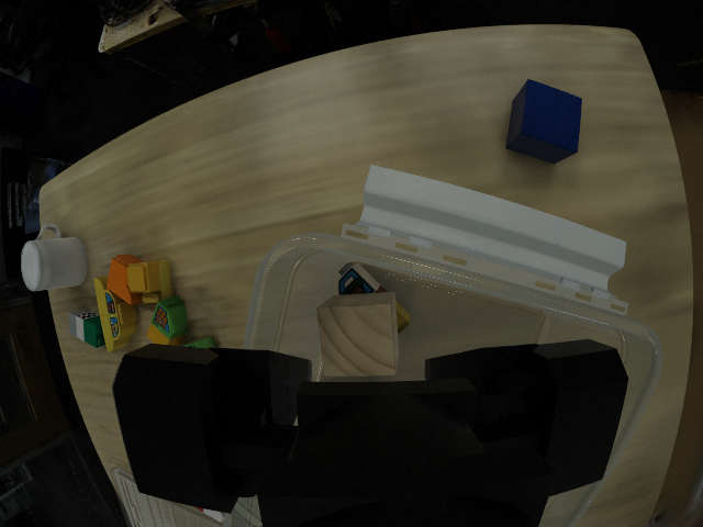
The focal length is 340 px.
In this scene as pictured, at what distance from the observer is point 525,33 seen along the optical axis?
10.32 inches

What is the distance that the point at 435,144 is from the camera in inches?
11.45

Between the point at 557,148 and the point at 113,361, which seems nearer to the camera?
the point at 557,148

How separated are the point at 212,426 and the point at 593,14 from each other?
1.754 m

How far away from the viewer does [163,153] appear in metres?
0.342

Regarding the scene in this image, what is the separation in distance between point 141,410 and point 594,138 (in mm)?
392

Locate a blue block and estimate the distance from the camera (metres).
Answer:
(545, 109), 0.223 metres

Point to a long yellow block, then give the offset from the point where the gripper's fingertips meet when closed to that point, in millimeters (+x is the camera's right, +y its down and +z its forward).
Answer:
(123, 326), offset (-285, 17, 154)

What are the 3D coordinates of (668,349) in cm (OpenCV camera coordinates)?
(35.8, 9.8, 25.8)

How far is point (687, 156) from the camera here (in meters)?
0.317

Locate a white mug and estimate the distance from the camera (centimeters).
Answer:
(68, 262), 34.5 centimeters

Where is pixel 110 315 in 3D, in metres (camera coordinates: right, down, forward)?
(-0.292, 0.063, 0.337)

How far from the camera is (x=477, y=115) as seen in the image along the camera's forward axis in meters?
0.281

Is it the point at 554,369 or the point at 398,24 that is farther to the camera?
the point at 398,24

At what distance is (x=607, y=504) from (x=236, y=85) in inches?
27.36

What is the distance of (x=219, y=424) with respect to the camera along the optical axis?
0.346 feet

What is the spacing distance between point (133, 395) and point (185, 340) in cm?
29.9

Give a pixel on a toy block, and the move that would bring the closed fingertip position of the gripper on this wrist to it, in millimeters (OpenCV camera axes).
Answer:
(363, 284), offset (0, -42, 88)

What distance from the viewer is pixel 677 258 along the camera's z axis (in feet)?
0.820

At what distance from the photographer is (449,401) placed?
83mm

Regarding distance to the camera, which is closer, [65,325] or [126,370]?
[126,370]
